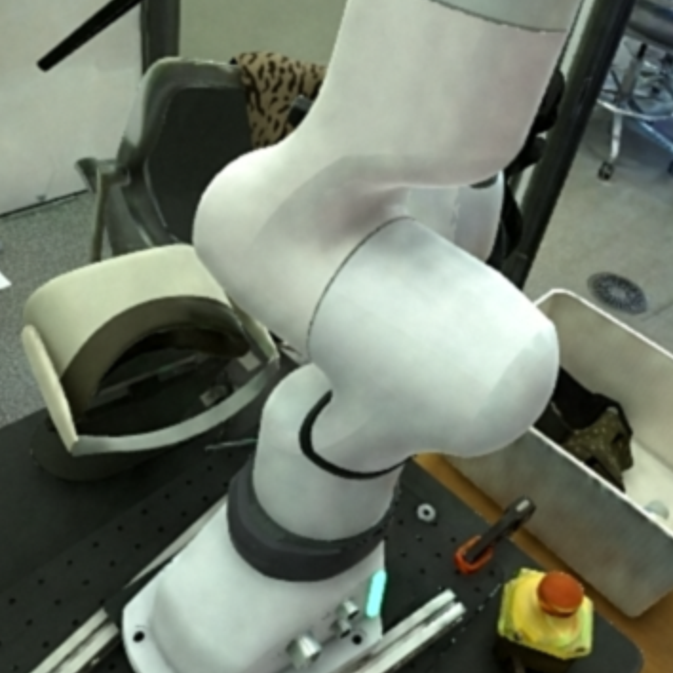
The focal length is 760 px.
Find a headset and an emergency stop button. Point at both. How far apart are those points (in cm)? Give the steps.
Headset: pixel (101, 326), depth ≈ 63.0 cm
Emergency stop button: pixel (542, 616), depth ≈ 66.8 cm
Gap in the image plane ≈ 45.4 cm
Depth gap = 66.8 - 63.0 = 3.8 cm
Total distance = √(gap in the image plane² + depth gap²) = √(45.4² + 3.8²) = 45.6 cm
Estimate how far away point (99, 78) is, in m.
2.257
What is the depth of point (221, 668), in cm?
55.2
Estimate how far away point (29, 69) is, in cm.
207.7
